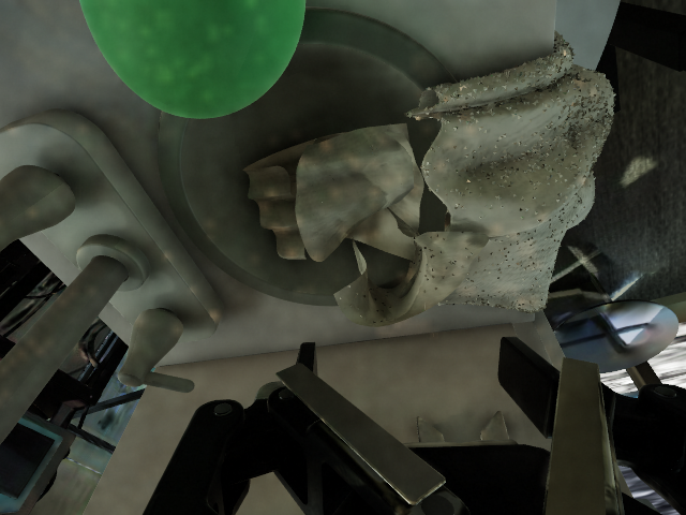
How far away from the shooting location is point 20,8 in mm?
146

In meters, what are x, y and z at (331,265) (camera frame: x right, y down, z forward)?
(-0.008, 0.006, 0.255)

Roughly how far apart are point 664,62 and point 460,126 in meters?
0.99

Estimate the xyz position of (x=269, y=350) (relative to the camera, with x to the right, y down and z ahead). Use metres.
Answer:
(-0.057, 0.072, 0.285)

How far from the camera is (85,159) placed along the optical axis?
0.17m

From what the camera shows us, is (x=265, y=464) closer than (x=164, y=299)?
Yes

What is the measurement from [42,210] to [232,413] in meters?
0.13

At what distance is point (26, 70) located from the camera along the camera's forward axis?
0.16 meters

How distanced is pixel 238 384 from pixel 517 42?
0.26 meters

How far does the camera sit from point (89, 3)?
95 mm

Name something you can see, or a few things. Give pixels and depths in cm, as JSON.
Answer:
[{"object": "crumpled beige-grey towel", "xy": [490, 174], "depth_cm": 16.5}]

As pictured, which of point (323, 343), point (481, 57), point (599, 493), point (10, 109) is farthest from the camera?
point (323, 343)

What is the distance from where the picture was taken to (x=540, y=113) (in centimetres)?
15.1

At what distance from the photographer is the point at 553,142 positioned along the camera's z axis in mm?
161

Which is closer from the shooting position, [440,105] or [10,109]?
[440,105]

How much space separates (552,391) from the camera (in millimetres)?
123

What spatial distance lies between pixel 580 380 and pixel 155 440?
26.5cm

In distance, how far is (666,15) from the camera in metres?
0.80
